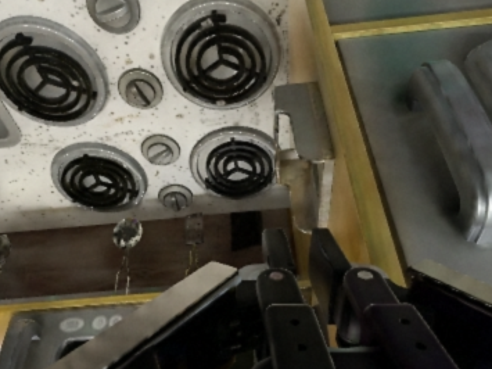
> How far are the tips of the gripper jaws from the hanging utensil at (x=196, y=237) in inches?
17.7 in.
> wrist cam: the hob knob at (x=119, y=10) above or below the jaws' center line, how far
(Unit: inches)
Up by 4.0 in.
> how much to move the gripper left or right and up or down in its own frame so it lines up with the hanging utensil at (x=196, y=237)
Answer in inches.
Left by 2.7 in, down by 7.0 in.
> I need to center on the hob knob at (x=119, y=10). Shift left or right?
Left.
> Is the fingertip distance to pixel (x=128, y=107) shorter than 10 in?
No.
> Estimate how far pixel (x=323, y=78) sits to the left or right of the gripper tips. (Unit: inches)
Right by 1.4 in.
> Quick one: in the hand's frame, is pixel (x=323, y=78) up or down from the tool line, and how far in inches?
Up by 2.1 in.
